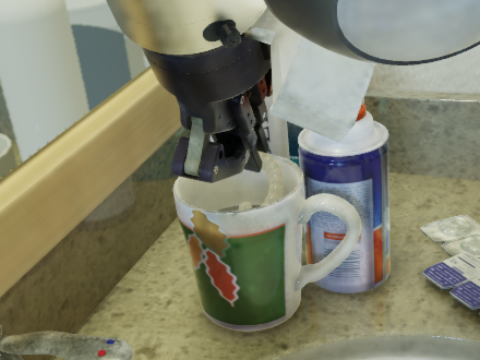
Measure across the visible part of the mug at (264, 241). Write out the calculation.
Real size: about 12.2 cm
Opposite edges: (191, 261), (359, 217)
Size in pixels = sqrt((359 - 191)^2 + (261 - 217)^2) = 174 px
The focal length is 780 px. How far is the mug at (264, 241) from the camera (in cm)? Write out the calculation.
Distance = focal length * real size / size in pixels = 780 * 12.2 / 174 = 54.7 cm
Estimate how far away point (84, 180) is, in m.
0.60
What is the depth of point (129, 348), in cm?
39.3
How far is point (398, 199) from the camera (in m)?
0.70
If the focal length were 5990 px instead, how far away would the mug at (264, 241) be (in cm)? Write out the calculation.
Distance = focal length * real size / size in pixels = 5990 * 12.2 / 174 = 420.0 cm
